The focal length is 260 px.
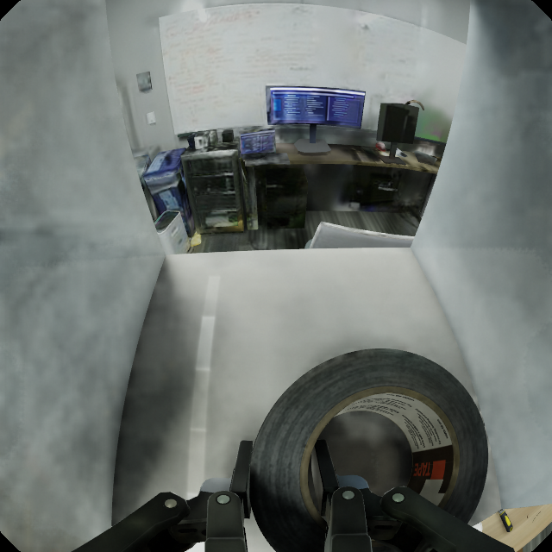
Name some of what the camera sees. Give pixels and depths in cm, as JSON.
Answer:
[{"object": "black tape roll", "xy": [350, 380], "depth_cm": 11.8}]

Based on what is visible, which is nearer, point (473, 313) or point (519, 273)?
point (519, 273)

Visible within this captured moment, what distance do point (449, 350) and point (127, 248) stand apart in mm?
292

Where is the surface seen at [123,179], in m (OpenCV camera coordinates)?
(-0.125, -0.079, 0.178)

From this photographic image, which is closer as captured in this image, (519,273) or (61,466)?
(61,466)

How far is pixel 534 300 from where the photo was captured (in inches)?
4.24

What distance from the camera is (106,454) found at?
121 millimetres

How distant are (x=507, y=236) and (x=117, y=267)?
0.957 ft

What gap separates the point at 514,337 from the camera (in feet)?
0.407

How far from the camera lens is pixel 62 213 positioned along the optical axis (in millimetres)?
110

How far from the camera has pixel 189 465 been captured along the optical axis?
13.4cm

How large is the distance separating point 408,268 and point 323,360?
147 mm

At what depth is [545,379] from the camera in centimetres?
8.9

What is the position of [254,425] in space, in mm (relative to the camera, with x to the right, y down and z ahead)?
(-14, 102, 157)

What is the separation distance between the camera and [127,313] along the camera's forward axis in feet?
0.610

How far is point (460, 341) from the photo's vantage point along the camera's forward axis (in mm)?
189

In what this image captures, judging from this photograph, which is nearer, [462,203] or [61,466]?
[61,466]
